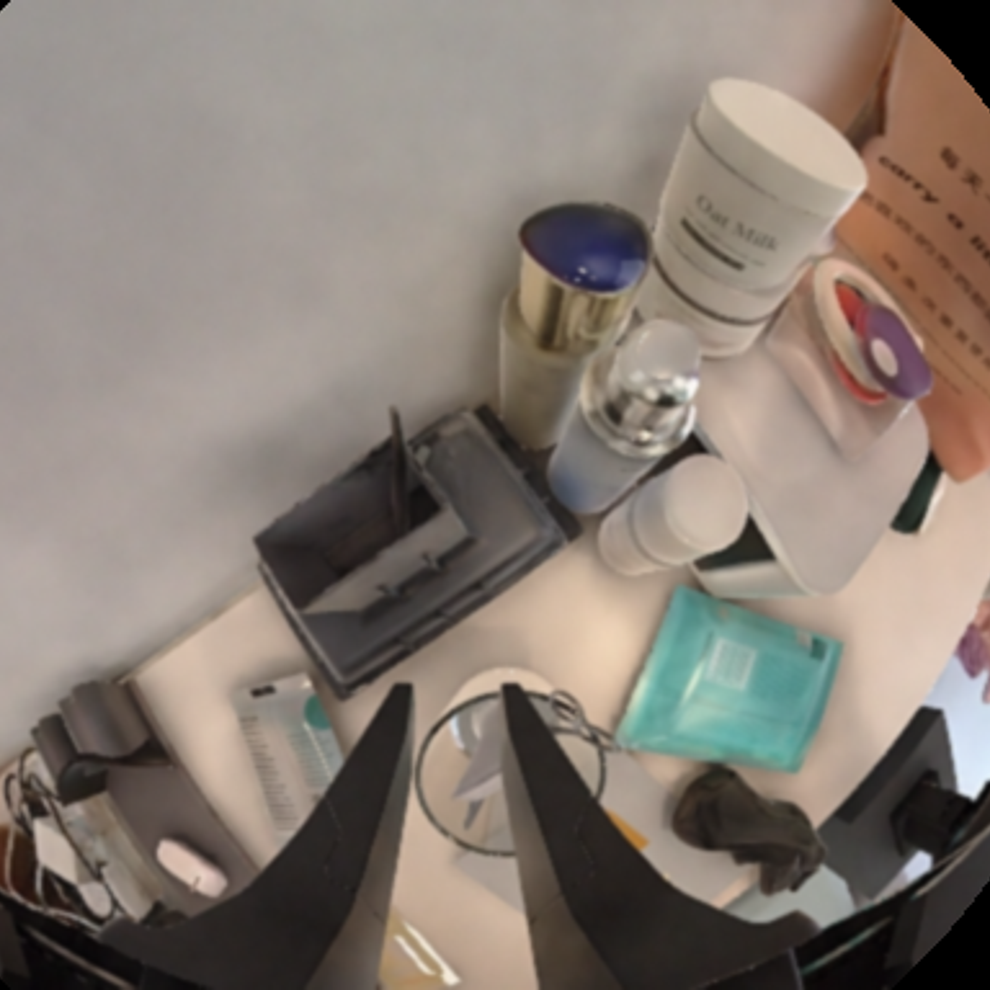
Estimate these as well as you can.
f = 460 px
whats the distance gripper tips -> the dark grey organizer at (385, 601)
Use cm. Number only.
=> 12.2
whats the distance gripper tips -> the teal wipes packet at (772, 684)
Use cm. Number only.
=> 24.6
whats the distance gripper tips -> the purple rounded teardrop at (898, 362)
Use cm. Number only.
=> 22.7
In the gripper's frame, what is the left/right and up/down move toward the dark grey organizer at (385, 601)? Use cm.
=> 3.3 left, 6.0 down
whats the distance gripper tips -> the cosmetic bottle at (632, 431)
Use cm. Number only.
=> 10.6
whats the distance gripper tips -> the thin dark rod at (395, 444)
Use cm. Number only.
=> 7.6
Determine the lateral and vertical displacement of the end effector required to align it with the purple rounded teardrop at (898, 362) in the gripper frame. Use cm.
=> 19.9 right, 7.9 up
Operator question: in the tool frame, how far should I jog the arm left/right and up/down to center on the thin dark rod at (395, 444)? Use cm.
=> 1.8 left, 3.5 up
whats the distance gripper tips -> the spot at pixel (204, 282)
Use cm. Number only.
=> 11.8
